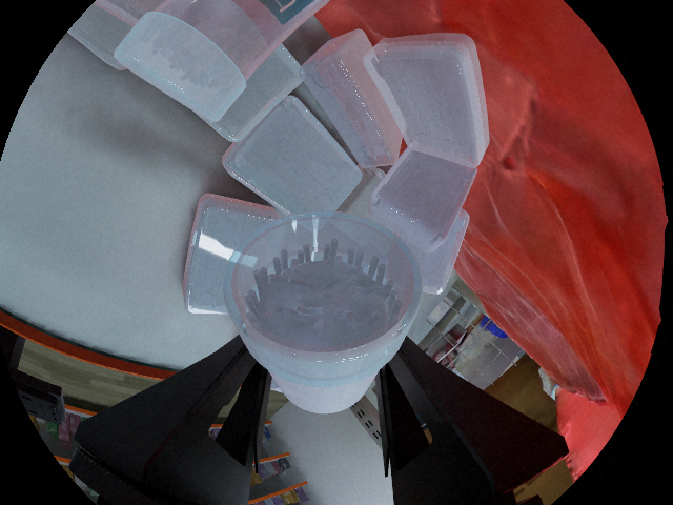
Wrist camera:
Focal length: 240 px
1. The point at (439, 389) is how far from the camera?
About 47 millimeters.
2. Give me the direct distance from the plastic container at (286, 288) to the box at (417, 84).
About 112 millimeters.
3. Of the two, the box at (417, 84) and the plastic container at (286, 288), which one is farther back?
The box.
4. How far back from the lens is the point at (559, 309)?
About 142 millimeters.
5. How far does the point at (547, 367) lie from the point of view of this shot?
About 263 millimeters.
